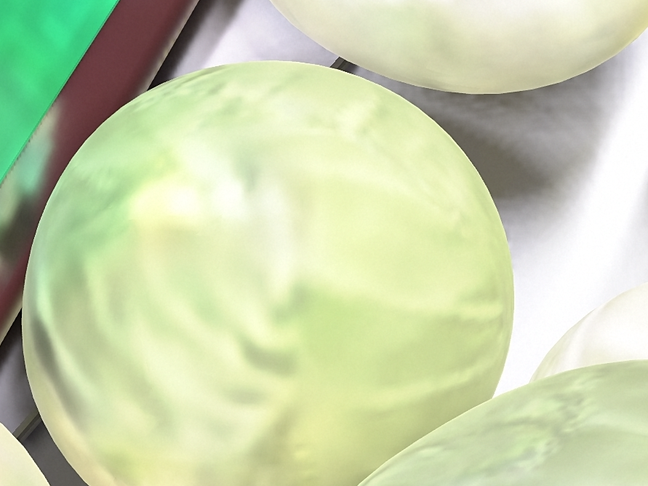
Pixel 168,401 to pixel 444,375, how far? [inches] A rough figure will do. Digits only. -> 2
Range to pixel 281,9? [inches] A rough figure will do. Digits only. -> 21
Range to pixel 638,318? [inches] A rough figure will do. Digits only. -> 19
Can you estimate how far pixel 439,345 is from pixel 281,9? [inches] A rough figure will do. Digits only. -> 4
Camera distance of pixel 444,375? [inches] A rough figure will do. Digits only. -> 19
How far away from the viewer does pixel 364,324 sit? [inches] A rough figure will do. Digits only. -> 18
